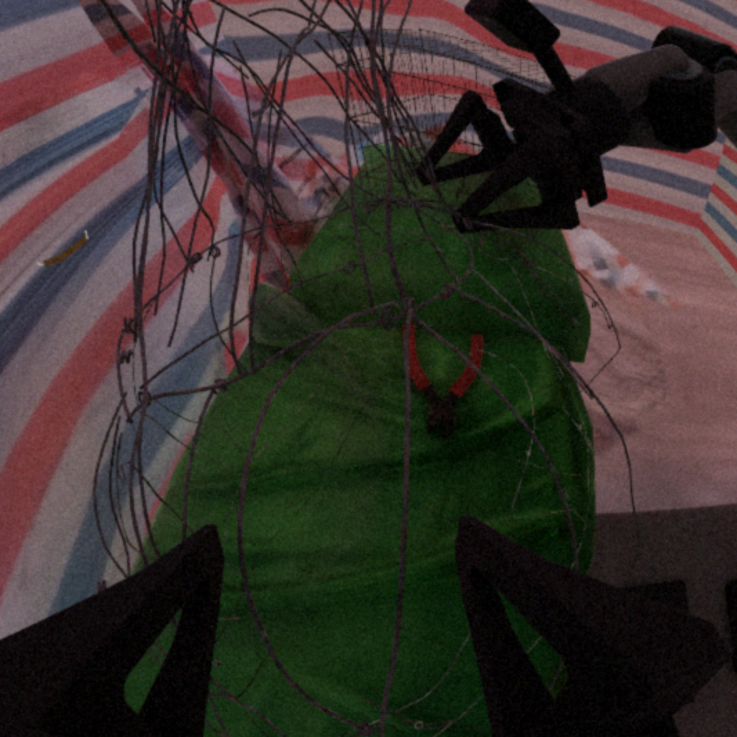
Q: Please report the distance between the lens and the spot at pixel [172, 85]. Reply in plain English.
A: Along the camera's viewing axis, the spot at pixel [172, 85] is 8.7 cm out.
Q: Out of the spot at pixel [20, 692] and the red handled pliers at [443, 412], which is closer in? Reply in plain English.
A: Between the spot at pixel [20, 692] and the red handled pliers at [443, 412], the one more in the foreground is the spot at pixel [20, 692].
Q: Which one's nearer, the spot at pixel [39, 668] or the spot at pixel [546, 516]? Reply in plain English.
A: In the depth comparison of the spot at pixel [39, 668] and the spot at pixel [546, 516], the closer one is the spot at pixel [39, 668].
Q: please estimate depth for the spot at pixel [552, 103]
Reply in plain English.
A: The picture puts the spot at pixel [552, 103] at a depth of 20.4 cm.
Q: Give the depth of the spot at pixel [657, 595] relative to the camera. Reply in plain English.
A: In camera coordinates, the spot at pixel [657, 595] has a depth of 44.9 cm.
